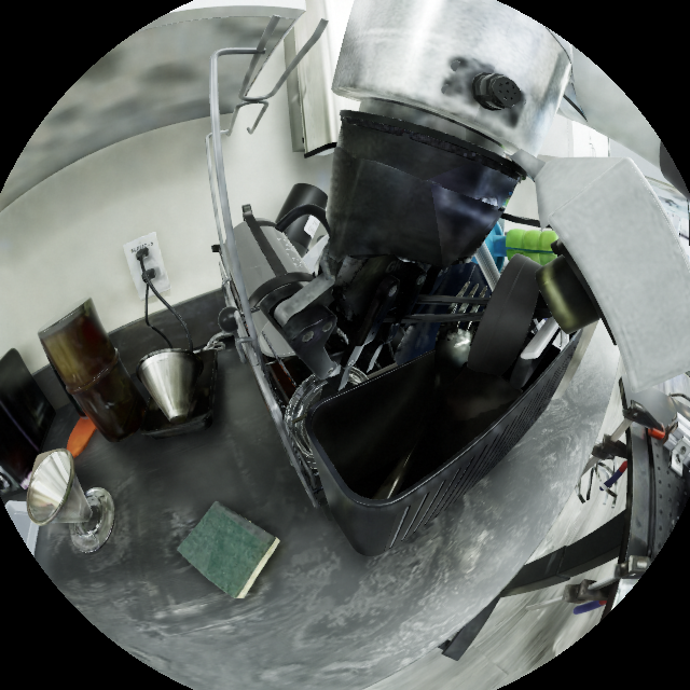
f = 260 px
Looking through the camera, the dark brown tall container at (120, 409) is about 268 mm away.
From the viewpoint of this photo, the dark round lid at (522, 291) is 103 mm away.
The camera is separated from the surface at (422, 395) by 164 mm.
